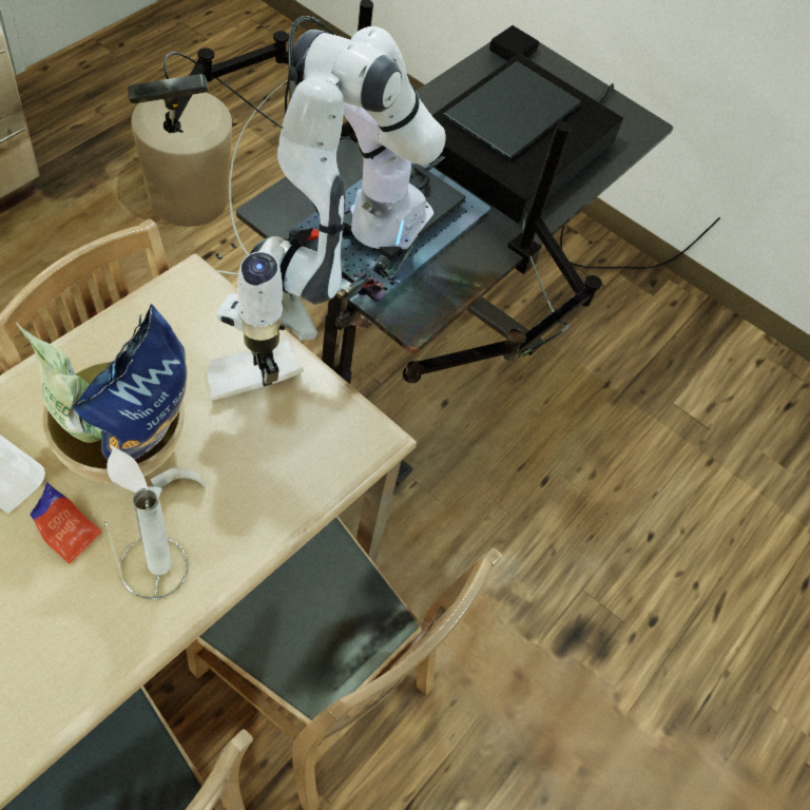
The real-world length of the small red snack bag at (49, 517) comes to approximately 0.4 ft.
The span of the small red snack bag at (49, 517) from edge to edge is 0.3 ft.
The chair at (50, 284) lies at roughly 7.1 ft from the camera.
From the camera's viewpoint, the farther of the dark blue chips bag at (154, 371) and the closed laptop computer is the closed laptop computer.
